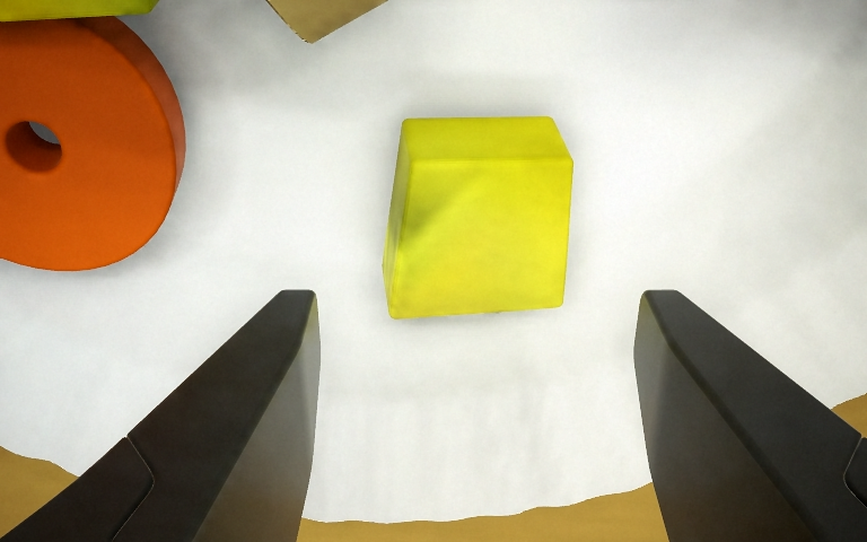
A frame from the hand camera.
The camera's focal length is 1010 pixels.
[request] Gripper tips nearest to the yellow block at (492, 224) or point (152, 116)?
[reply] the yellow block at (492, 224)
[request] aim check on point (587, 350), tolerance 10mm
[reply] nope
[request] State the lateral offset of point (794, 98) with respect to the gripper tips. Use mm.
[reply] 46mm to the right
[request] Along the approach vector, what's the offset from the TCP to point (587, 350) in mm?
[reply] 24mm
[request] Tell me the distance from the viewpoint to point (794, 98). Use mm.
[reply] 143mm
